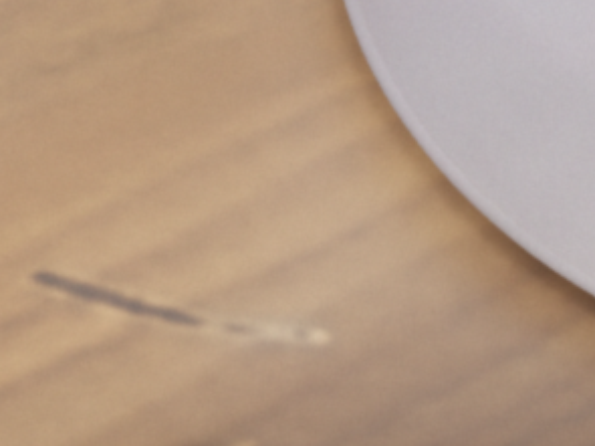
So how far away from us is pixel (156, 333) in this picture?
14.2 cm
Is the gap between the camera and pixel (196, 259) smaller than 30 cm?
Yep
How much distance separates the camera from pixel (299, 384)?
14.3 cm
